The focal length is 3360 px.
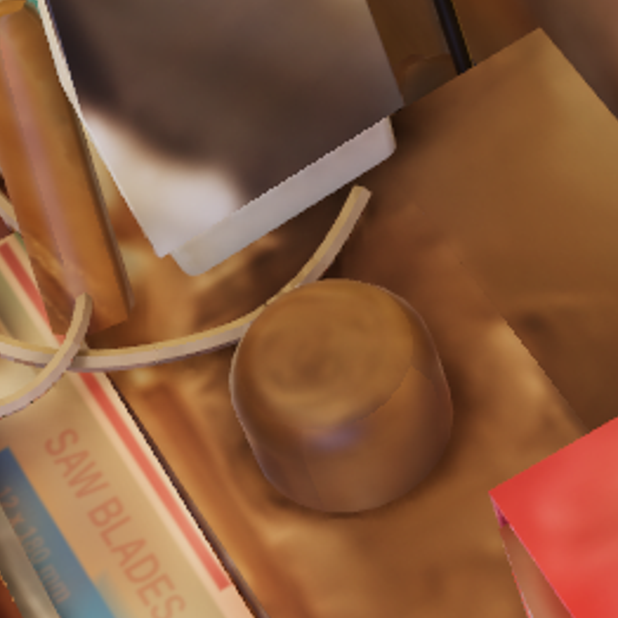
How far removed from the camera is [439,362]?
119.3cm

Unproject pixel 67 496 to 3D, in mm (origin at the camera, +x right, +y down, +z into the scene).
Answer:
(-88, 68, 1217)

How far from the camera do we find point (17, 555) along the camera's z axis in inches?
47.36

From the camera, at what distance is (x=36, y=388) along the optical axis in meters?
1.21

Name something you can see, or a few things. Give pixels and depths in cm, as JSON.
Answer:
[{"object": "short brown cylinder", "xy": [338, 373], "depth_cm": 116.2}, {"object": "wooden tool handle", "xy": [64, 206], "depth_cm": 122.4}]

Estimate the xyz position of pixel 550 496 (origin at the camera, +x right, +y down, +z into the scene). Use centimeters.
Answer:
(7.5, 5.8, 104.5)

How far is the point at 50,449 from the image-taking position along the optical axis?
1.23 m

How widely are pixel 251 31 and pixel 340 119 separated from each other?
0.06m

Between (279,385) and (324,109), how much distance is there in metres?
0.13

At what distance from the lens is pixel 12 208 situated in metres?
1.27

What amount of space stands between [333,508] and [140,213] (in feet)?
0.43

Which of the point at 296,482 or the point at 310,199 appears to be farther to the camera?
the point at 310,199

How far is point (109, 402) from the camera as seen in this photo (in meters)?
1.24

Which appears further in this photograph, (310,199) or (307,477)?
(310,199)

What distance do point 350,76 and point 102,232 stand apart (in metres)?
0.11

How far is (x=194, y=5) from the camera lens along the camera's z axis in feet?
3.87

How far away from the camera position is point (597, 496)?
104.2cm
